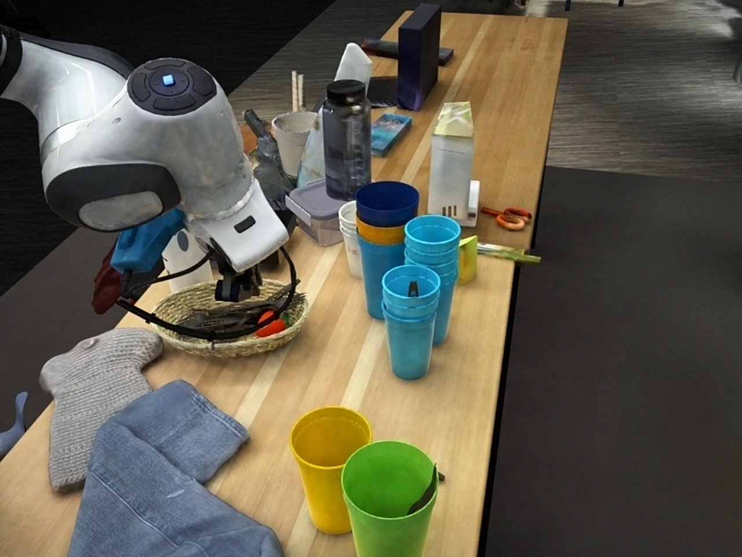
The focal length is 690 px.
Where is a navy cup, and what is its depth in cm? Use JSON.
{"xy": [404, 206], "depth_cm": 103.2}
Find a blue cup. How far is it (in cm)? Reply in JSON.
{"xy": [396, 285], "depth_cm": 93.9}
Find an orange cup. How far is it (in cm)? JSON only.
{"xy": [372, 236], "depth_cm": 98.0}
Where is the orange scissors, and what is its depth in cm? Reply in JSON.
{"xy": [486, 210], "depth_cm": 133.6}
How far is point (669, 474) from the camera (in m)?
2.00
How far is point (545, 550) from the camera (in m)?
1.81
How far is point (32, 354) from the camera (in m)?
2.49
